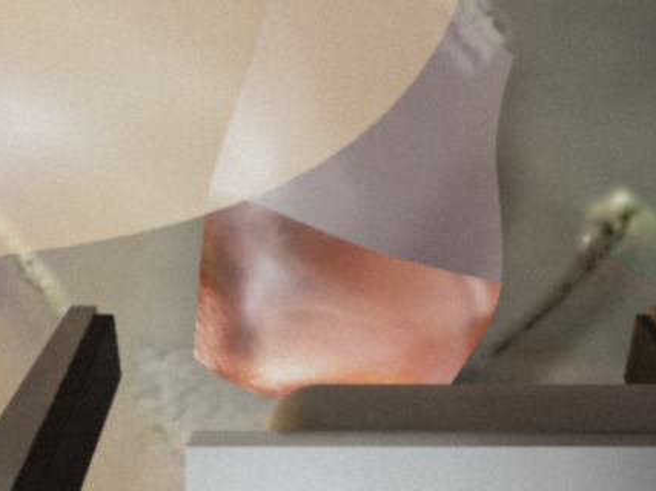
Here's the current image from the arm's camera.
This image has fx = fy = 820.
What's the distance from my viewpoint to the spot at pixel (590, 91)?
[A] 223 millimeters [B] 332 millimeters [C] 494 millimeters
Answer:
[A]
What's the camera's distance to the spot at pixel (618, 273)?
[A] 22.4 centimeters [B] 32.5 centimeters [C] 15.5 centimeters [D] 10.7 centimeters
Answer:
[A]
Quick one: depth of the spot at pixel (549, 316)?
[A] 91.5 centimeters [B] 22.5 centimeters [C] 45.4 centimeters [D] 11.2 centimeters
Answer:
[B]
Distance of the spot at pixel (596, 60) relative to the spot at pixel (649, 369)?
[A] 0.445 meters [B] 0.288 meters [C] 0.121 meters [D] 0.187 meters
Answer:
[C]
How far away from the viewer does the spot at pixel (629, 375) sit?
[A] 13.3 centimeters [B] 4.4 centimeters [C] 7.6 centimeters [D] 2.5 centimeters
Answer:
[A]
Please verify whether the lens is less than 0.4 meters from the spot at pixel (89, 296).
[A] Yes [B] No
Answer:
[A]
